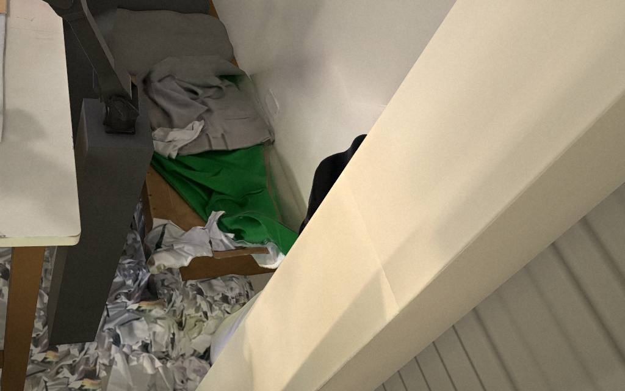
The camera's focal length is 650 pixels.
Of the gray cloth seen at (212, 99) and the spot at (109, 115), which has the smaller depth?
The spot at (109, 115)
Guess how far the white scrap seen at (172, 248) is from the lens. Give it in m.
2.09 m
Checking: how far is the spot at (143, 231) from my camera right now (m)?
2.19 m
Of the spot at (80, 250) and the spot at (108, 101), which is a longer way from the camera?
The spot at (80, 250)
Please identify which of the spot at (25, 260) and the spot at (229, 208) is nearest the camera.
The spot at (25, 260)
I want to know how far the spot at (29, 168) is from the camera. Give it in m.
1.29 m
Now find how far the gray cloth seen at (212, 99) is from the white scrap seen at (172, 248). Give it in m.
0.72 m
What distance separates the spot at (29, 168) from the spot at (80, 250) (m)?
0.45 m
